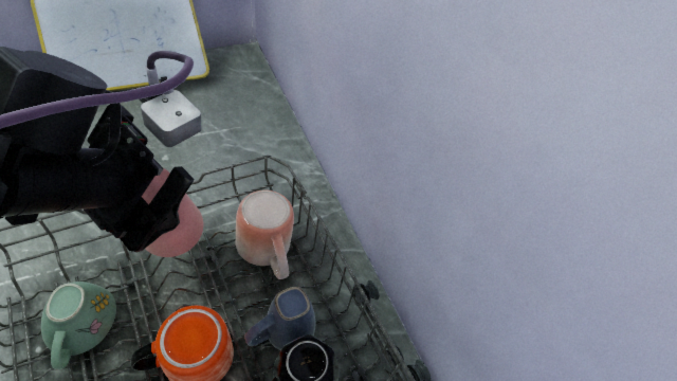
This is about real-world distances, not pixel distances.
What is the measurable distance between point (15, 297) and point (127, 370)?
8.01 inches

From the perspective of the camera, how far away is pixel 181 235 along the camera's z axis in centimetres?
54.9

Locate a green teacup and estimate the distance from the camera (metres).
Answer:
[68,324], 0.523 metres

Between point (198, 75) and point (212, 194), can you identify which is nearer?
point (212, 194)

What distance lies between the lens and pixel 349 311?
65.4 cm

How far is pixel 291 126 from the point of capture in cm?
89.3

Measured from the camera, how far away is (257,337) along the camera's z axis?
580mm

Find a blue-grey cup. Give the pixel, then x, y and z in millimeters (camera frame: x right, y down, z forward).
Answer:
(292, 318), at (-57, 159, 533)

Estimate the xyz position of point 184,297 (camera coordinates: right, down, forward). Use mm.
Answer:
(-230, 160, 636)

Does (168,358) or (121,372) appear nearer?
(168,358)

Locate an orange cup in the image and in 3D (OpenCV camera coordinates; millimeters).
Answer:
[183, 337], at (-186, 176, 512)

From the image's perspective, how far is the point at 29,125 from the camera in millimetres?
308

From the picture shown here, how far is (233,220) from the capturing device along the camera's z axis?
2.398 ft

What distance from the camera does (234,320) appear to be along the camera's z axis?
61.9 cm

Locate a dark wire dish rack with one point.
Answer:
[423, 374]

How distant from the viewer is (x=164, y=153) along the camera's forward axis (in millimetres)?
804

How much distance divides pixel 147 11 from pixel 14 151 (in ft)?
2.300

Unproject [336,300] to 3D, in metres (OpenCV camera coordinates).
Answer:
(-0.002, 0.170, 0.664)

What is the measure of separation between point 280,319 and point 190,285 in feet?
0.630

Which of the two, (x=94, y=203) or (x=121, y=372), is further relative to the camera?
(x=121, y=372)

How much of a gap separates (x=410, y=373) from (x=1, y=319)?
0.557 meters
